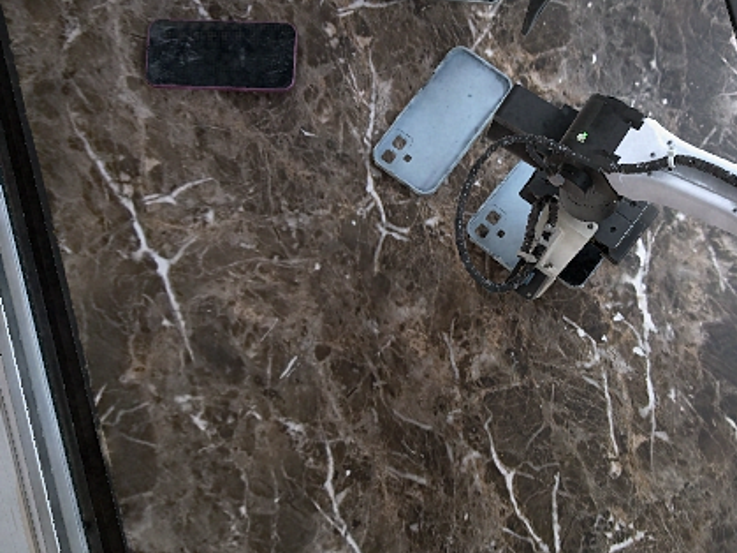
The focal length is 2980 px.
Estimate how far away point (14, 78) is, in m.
2.951
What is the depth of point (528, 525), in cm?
286.1
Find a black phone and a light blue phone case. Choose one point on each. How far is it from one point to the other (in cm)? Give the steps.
Black phone: pixel (231, 69), depth ≈ 295.1 cm
Light blue phone case: pixel (461, 110), depth ≈ 295.6 cm
Difference across the image ≈ 23.2 cm
Depth difference = 295.6 - 295.1 = 0.5 cm
Straight-line distance = √(difference across the image² + depth difference²) = √(23.2² + 0.5²) = 23.2 cm
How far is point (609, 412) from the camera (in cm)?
289.0
